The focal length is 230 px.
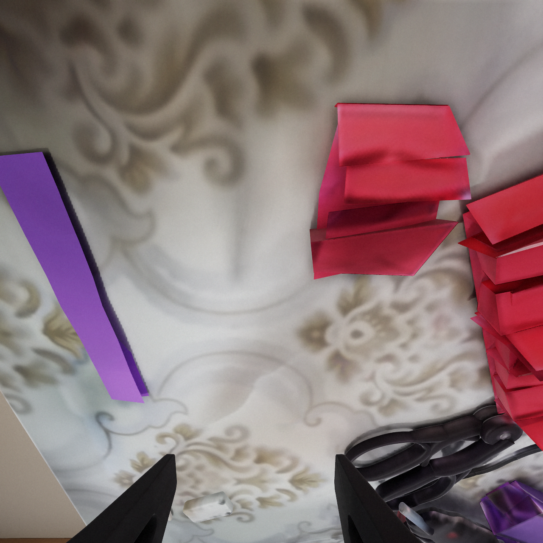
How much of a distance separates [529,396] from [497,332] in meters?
0.060

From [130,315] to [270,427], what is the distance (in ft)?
0.422

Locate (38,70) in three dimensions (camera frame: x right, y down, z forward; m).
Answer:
(-0.091, -0.079, 0.092)

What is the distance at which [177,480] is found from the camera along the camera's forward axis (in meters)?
0.204

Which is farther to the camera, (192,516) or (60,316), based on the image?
(192,516)

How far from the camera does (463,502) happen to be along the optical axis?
0.722ft

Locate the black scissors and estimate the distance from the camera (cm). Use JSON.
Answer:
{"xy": [457, 468], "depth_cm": 17.0}

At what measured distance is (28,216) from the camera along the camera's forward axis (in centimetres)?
11.1

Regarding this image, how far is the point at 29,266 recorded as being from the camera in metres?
0.124

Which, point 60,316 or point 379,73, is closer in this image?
point 379,73

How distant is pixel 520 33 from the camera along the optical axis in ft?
0.288

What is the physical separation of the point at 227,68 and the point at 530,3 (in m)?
0.112

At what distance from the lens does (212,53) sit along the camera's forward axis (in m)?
0.090

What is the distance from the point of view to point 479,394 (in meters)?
0.163

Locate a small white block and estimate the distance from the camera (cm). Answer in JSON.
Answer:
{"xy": [210, 505], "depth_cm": 20.5}

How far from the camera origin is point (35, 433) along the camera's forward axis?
0.179m

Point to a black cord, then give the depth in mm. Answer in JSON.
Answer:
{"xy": [516, 456], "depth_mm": 177}

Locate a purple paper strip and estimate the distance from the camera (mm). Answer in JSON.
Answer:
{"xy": [36, 209], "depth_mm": 110}

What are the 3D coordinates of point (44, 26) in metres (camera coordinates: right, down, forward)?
(-0.084, -0.090, 0.086)

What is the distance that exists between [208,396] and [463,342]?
16.9 centimetres

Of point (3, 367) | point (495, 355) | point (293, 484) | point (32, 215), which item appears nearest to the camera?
point (32, 215)
